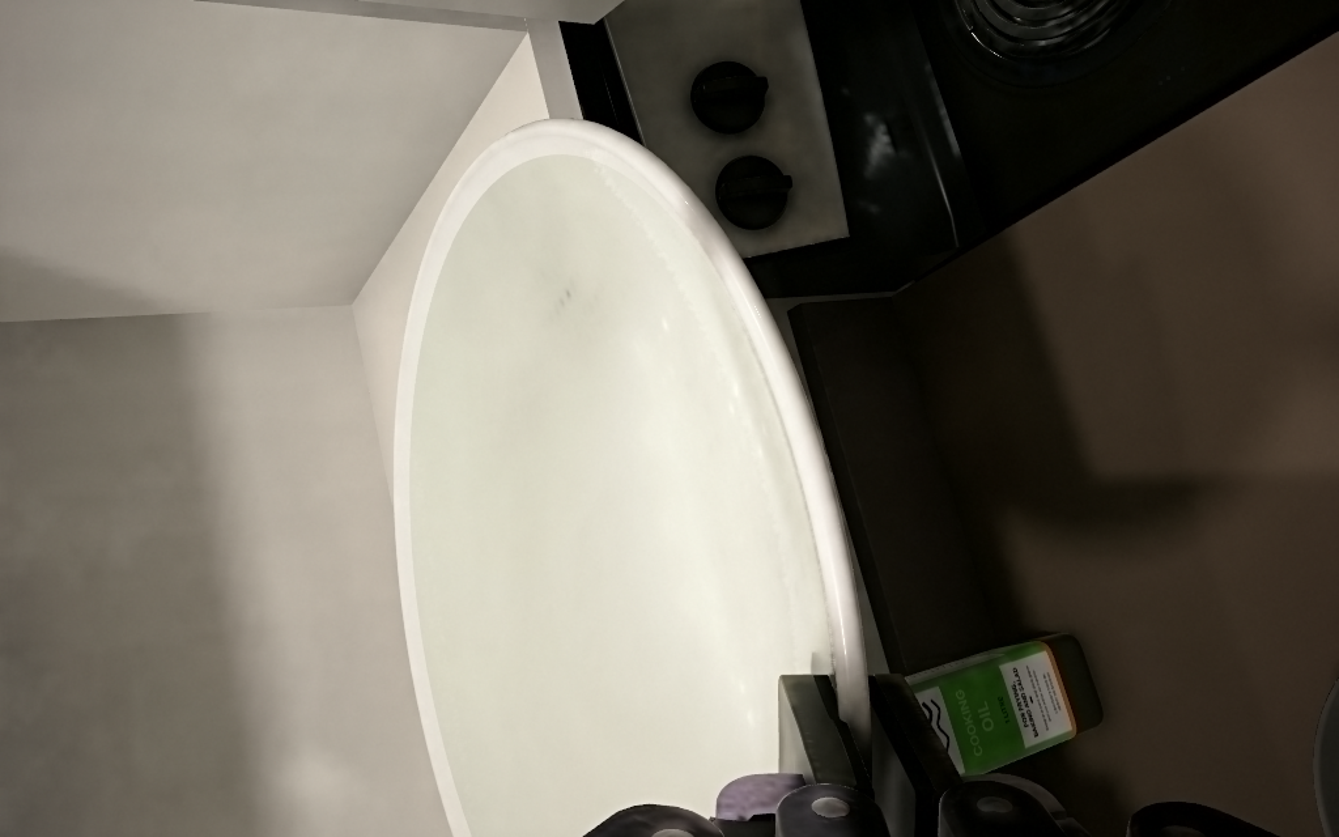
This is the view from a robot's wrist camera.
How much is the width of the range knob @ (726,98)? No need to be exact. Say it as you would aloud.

two inches

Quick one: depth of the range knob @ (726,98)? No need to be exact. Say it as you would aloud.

thirty-one inches

